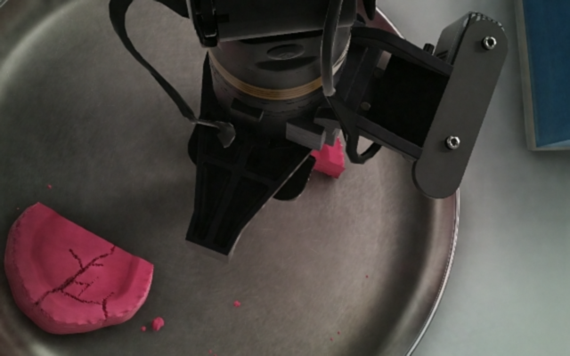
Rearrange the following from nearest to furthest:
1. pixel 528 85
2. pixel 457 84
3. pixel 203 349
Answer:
pixel 457 84, pixel 203 349, pixel 528 85

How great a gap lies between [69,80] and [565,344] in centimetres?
28.4

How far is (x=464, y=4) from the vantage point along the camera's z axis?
0.79 meters

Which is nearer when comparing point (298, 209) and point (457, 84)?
point (457, 84)

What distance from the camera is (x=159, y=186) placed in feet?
2.40

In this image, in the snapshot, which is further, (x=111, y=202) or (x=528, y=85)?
(x=528, y=85)

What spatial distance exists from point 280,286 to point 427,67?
172mm

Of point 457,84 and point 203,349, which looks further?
point 203,349

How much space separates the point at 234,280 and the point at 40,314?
99mm

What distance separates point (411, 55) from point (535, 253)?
20.3cm

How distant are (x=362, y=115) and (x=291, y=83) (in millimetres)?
56

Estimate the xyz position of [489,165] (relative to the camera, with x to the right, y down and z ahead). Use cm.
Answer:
(10.5, -0.7, 77.3)

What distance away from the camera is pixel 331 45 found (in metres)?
0.50

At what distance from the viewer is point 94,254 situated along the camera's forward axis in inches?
27.47

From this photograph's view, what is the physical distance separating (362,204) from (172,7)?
0.729ft

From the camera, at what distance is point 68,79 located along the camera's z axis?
0.73 meters

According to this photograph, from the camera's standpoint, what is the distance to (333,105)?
1.930ft

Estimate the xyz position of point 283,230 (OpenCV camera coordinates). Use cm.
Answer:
(-0.1, 2.6, 74.2)

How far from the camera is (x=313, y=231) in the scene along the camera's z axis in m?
0.75

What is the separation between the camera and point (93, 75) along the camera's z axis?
0.73 m

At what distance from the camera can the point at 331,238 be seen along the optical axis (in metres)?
0.75

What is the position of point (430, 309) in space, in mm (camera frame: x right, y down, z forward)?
(72, 65, 737)

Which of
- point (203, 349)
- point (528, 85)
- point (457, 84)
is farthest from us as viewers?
point (528, 85)
